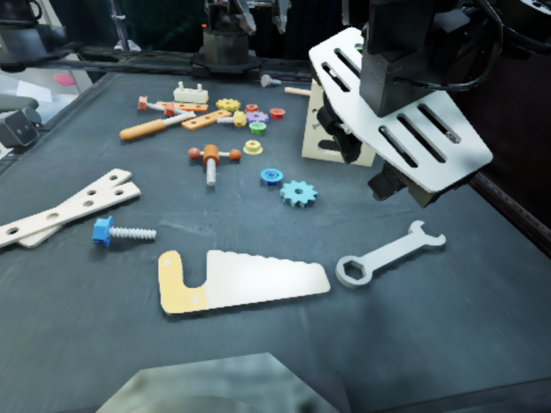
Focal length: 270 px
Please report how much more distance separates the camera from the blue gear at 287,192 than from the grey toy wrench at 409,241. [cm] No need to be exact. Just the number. 6
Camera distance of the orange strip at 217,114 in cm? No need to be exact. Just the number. 58
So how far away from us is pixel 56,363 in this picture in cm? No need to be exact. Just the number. 21
